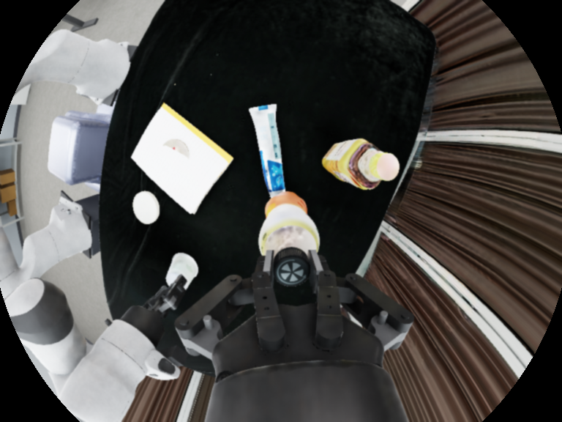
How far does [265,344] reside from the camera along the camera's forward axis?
7.4cm

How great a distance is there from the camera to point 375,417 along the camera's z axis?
0.027 meters

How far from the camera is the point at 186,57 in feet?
1.027

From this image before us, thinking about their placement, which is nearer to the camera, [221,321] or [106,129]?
[221,321]

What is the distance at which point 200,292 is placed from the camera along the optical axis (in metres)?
0.467

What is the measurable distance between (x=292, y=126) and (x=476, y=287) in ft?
2.012

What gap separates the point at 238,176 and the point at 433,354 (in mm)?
742

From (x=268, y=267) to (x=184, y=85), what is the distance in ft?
1.340

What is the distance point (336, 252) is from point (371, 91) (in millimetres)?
355

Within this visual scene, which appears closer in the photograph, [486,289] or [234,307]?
[234,307]

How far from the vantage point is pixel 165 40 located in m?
0.295

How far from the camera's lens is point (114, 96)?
0.324 metres

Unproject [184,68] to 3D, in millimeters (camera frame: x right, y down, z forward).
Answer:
(-209, -307, 321)

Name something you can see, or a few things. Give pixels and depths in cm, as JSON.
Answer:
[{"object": "yellow drink bottle", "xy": [340, 163], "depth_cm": 25.6}, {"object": "off-white disc", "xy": [143, 204], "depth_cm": 39.3}, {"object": "flat white rectangle", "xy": [178, 185], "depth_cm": 37.4}]

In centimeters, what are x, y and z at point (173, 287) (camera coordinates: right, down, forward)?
(-18.4, 13.2, 29.4)

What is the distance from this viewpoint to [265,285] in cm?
12.3

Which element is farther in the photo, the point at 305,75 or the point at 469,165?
the point at 469,165

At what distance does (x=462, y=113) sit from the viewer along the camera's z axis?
0.451 m
